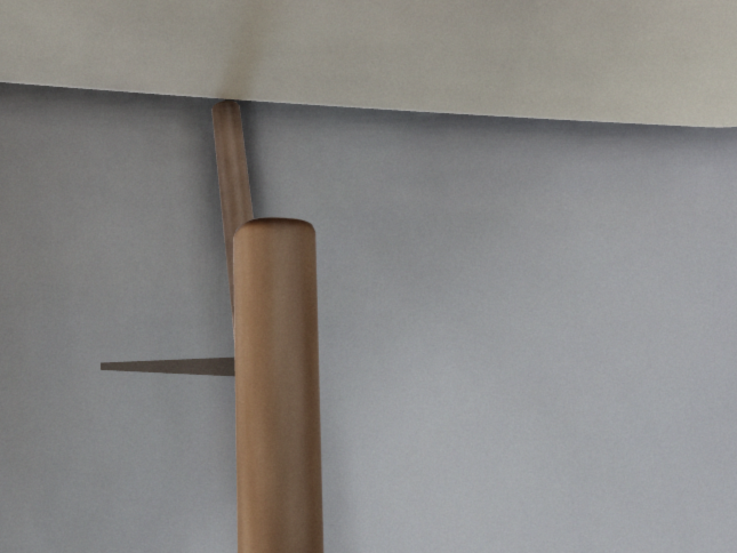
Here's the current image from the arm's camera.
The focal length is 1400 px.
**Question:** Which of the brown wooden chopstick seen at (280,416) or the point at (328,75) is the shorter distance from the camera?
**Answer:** brown wooden chopstick seen at (280,416)

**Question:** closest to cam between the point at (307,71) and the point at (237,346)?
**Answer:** point at (237,346)

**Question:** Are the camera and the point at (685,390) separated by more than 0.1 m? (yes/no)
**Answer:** Yes.

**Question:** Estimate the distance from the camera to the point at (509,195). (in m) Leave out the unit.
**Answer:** 0.272

